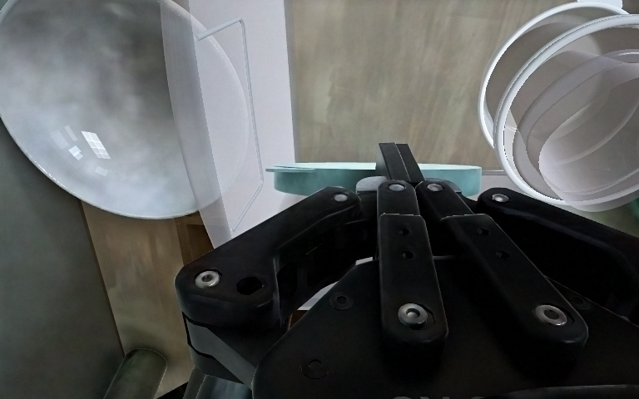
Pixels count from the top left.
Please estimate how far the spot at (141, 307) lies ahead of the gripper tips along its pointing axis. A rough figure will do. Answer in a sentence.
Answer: Counting only the direction the gripper points, the spot at (141, 307) is ahead of the jaw tips by 13 cm.
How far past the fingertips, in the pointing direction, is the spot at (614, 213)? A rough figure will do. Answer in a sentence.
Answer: The fingertips would come level with the spot at (614, 213) after a forward move of 6 cm.
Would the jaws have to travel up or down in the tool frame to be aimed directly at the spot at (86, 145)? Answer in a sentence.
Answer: For pointing at the spot at (86, 145), the required vertical shift in the end effector's frame is down.
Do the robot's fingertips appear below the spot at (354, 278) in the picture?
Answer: No.
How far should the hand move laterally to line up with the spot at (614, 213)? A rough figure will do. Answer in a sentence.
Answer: Laterally, the spot at (614, 213) lies away from the gripper tips by 15 cm to the right.
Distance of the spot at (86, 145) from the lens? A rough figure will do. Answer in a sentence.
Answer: In camera coordinates, the spot at (86, 145) has a depth of 27 cm.
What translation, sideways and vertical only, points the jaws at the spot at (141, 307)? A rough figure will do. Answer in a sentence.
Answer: To center the spot at (141, 307) on the tool axis, the gripper moves 21 cm to the left and 22 cm down.
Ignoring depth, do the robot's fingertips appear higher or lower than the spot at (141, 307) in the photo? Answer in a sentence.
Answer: In the photo, the robot's fingertips appear higher than the spot at (141, 307).
